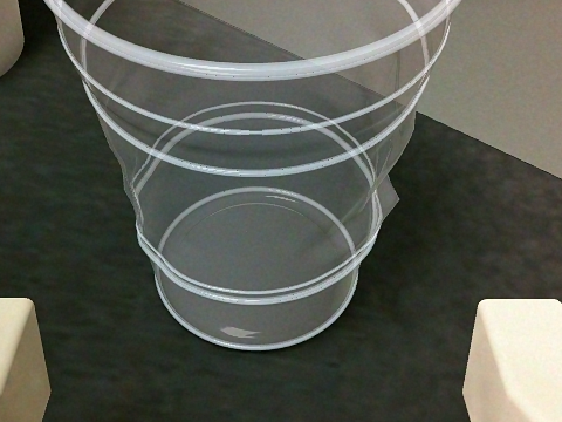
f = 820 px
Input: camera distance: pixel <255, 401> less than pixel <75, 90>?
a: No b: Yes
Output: b: Yes
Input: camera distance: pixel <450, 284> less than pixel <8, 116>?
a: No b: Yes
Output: b: Yes
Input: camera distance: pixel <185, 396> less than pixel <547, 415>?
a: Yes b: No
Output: b: No
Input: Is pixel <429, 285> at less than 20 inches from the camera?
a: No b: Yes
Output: b: Yes
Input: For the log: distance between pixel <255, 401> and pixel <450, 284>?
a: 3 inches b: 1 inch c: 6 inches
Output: a: 3 inches
